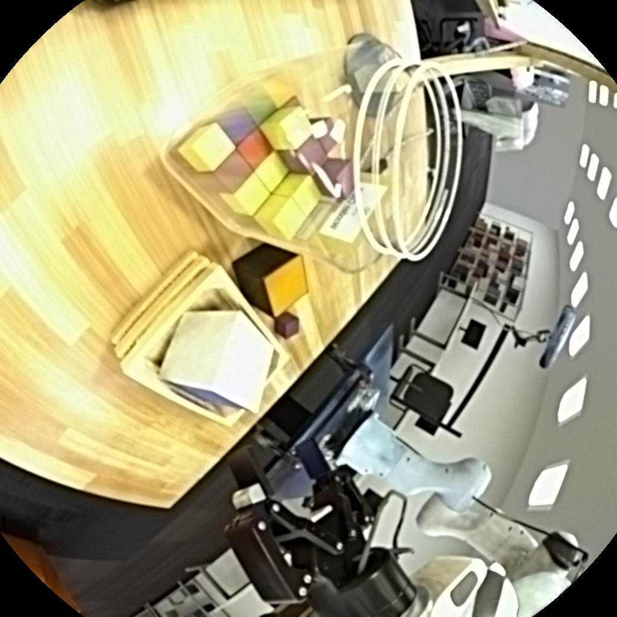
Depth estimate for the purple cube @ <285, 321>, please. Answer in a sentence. The purple cube @ <285, 321> sits about 13.6 inches away.
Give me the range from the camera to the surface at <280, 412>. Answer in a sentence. The camera is 24.0 inches from the surface at <280, 412>.
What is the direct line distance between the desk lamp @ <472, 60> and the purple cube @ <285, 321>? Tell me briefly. Roughly 17.1 inches.
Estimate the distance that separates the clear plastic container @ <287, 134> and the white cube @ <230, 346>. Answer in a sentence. I'd say 6.4 inches.
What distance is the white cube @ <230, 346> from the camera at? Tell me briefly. Maybe 7.9 inches.
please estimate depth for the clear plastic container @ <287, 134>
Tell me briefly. Somewhere near 3.2 inches.
